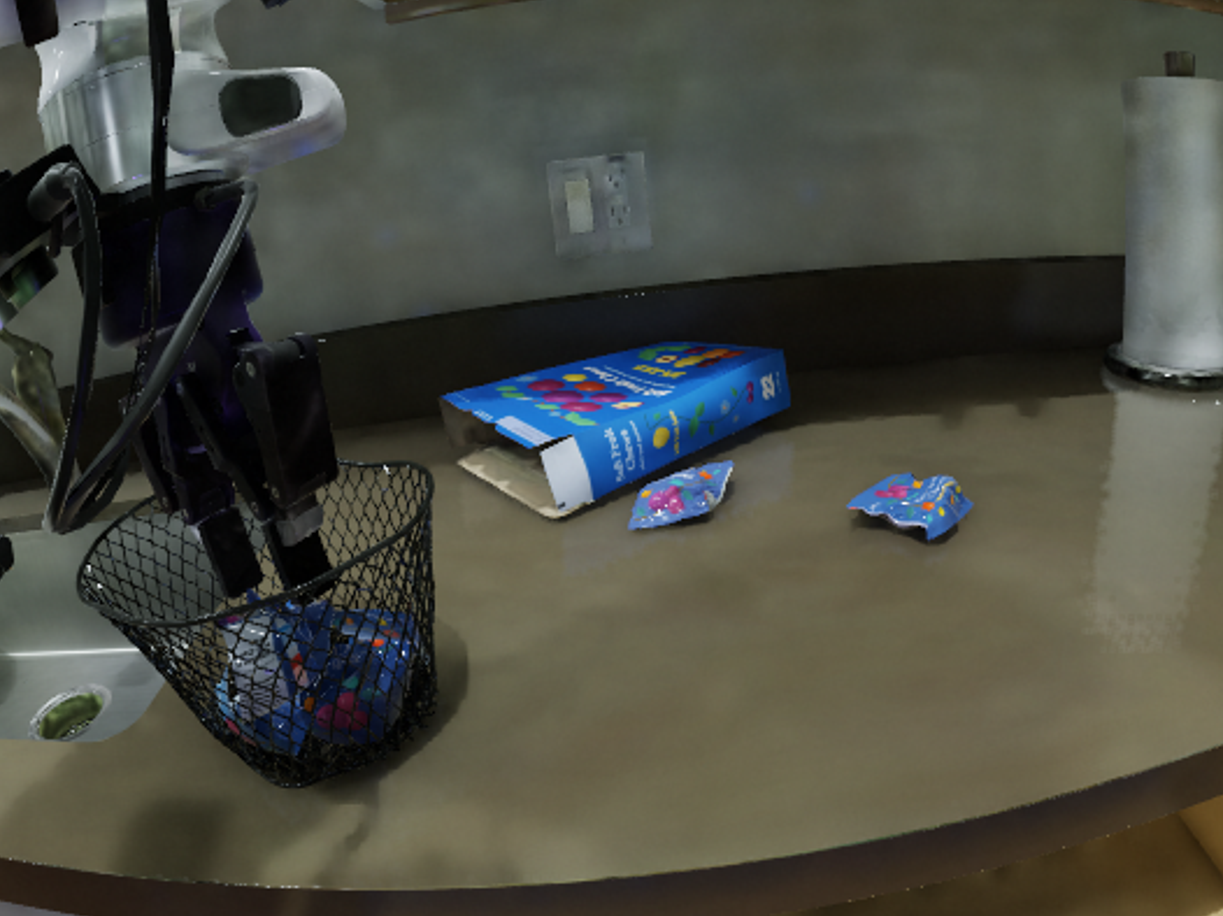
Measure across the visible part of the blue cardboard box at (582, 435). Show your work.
Real span ≈ 29.1 cm
Edges: (460, 466), (788, 384)
Apparent span = √((788 - 460)² + (466 - 384)²) = 338 px
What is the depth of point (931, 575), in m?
0.46
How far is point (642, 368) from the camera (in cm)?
72.7
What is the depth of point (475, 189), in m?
0.77
